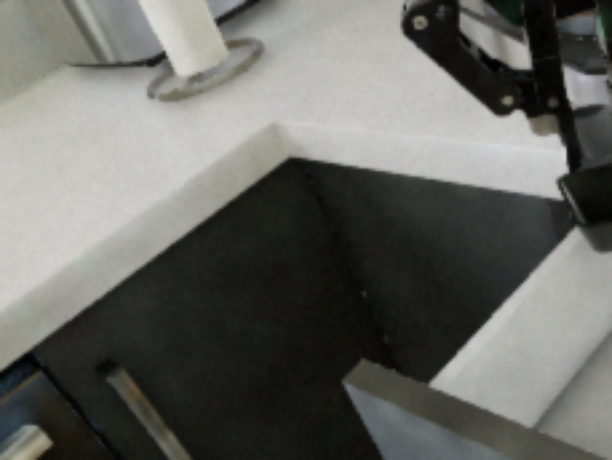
Which object lies further away from the lens, pixel column 501, row 175 or pixel column 207, row 169?
Pixel column 207, row 169.
What's the distance from my viewpoint to pixel column 249, row 319?
73.5 cm.
Depth estimate for pixel column 455, row 239, please.
63.1 cm.
Where along the depth axis is pixel column 404, row 439, counting from the camera?
41.2 cm.
